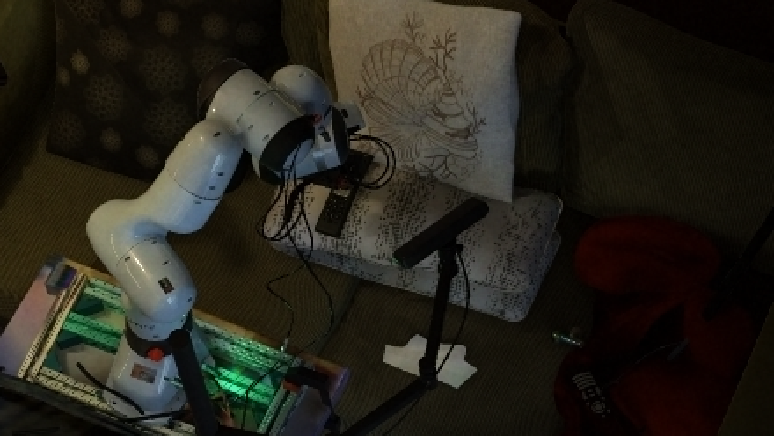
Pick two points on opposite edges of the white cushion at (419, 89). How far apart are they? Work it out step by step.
Actual span ≈ 39.0 cm
Edges: (334, 73), (518, 108)
Span in the image = √((518 - 334)² + (108 - 73)²) = 187 px
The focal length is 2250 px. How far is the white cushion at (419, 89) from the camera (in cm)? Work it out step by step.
Distance = focal length · actual span / span in the image = 2250 · 39.0 / 187 = 469.3 cm
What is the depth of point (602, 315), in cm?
444.8
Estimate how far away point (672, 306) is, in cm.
431.9
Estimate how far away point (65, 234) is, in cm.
472.1
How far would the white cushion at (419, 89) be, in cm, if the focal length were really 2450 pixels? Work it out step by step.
Distance = focal length · actual span / span in the image = 2450 · 39.0 / 187 = 511.0 cm
